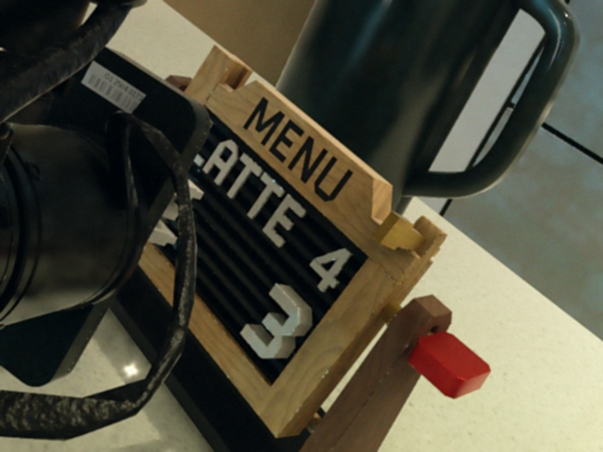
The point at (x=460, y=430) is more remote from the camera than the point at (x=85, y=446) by 5.0 inches.
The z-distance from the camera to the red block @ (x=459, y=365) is 11.2 inches.
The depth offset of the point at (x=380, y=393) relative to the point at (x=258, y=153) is -2.1 inches.
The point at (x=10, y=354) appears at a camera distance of 9.5 inches.
